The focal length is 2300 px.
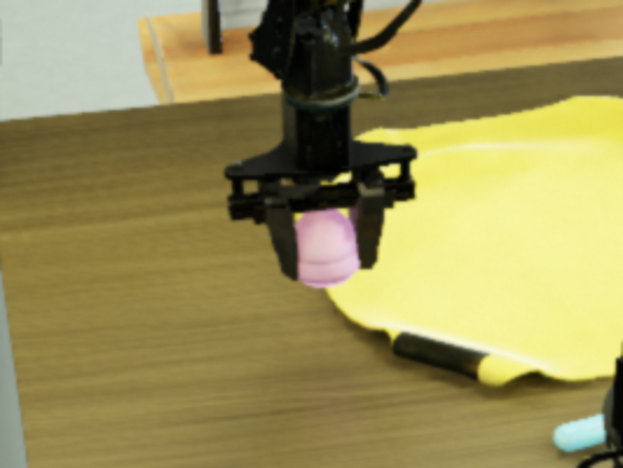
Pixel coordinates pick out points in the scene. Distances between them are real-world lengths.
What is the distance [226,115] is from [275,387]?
12.18 inches

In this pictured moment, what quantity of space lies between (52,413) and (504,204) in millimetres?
322

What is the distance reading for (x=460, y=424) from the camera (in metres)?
1.188

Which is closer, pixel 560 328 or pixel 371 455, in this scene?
pixel 371 455

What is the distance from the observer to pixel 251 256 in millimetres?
1335

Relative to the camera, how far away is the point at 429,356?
1.225 meters

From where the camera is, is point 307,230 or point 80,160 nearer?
point 307,230

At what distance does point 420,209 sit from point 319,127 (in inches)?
8.05

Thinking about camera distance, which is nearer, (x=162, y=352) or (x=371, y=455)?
(x=371, y=455)

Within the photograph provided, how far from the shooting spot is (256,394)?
1216mm

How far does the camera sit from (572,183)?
1.395 metres

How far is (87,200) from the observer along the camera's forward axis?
1.396 metres

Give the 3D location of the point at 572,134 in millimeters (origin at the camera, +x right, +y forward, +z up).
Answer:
(164, 1447, 62)

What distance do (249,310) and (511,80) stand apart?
1.047 ft

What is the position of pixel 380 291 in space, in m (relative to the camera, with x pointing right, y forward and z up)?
(0.039, 1.296, -0.032)

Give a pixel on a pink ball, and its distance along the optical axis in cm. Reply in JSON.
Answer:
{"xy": [331, 244], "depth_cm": 121.1}

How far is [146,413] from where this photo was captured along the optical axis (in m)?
1.203

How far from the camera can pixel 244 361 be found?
1242 millimetres
